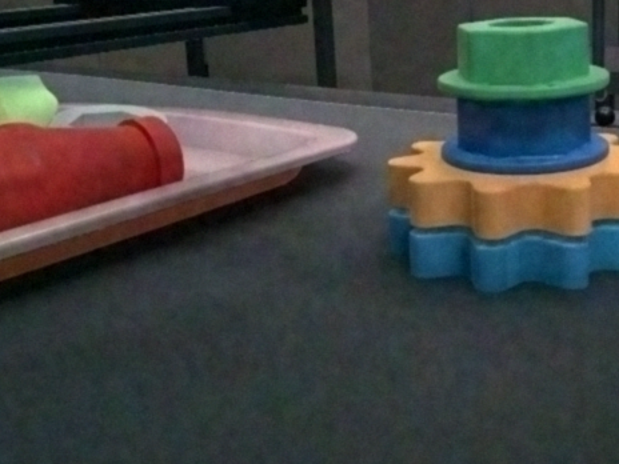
- the spot at column 475, row 383 distance from lens: 14cm
- the green toy near column 490, row 72 distance to camera: 18cm
- closest to lens, the spot at column 278, row 427 or the spot at column 255, row 104: the spot at column 278, row 427
- Euclidean the spot at column 92, row 319–the green toy near column 490, row 72: 9cm
- d(the spot at column 270, row 422, the spot at column 475, row 383): 3cm
- the spot at column 270, row 422 or the spot at column 46, row 68 nearer camera: the spot at column 270, row 422
- depth at the spot at column 92, row 319: 18cm
- sensor-to-spot at column 223, row 263 distance: 21cm
